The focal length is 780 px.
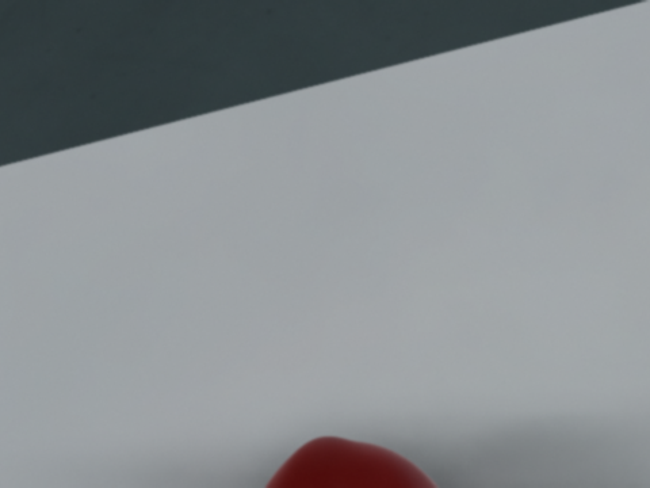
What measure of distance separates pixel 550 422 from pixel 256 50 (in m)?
1.431

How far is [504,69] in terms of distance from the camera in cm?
25.3

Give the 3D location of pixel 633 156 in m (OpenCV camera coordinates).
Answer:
(0.090, -0.025, 0.222)

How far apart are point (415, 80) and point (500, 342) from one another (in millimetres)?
101

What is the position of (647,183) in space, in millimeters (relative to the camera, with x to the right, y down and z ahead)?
(92, -17, 216)

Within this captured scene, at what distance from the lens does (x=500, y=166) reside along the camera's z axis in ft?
0.764

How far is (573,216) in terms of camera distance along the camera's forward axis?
0.713 ft

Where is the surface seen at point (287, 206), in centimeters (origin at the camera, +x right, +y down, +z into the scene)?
(-1.2, -1.2, 24.6)

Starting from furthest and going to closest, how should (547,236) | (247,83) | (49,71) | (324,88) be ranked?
(49,71) → (247,83) → (324,88) → (547,236)

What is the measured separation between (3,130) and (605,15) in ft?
5.105

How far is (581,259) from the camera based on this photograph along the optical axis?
0.687 ft

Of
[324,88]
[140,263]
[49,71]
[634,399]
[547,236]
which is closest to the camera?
[634,399]

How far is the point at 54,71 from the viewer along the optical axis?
1672mm

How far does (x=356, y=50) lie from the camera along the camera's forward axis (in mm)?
1469

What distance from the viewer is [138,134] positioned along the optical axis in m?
0.282

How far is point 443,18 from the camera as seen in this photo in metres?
1.455

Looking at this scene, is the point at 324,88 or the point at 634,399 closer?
the point at 634,399

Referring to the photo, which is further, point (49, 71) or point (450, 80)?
point (49, 71)

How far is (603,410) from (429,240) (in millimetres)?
68

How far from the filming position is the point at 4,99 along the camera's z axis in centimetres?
166.4

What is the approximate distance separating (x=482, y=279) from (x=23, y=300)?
14.6cm
